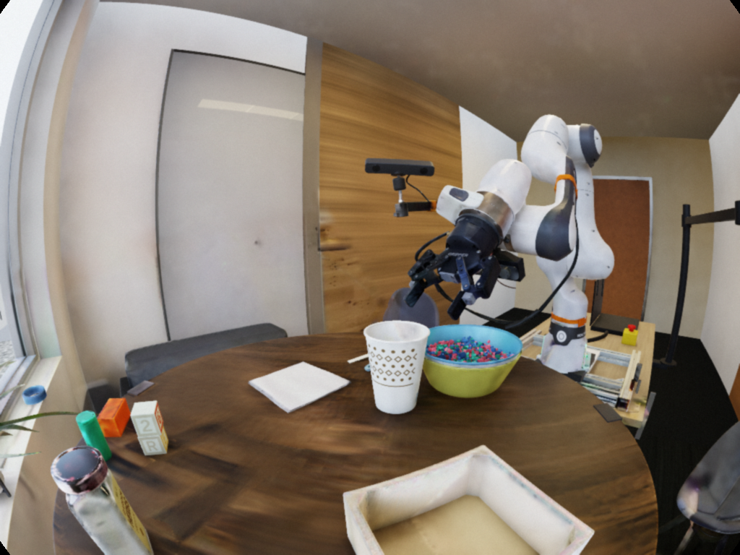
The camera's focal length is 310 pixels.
Pixel 623,339 sits 101.8 cm from the camera.
The range from the camera to pixel 159,380 is 45.6 cm.
From where the picture was taken, the green cylinder block located at 92,428 is about 22.6 cm away.
The real-world distance between the yellow green bowl located at 456,384 and the green cylinder block located at 92,428 is approximately 47.3 cm.
Between pixel 173,247 and the white toy blocks located at 144,422, the lens is nearest to the white toy blocks located at 144,422.
Seen from the camera, the white cup located at 399,363 lies at a depth of 37.8 cm.
Measured from the camera, the yellow green bowl located at 456,384 is 41.1 cm away.
Comparing pixel 68,277 with the white napkin located at 295,386, the object at greater depth is pixel 68,277.
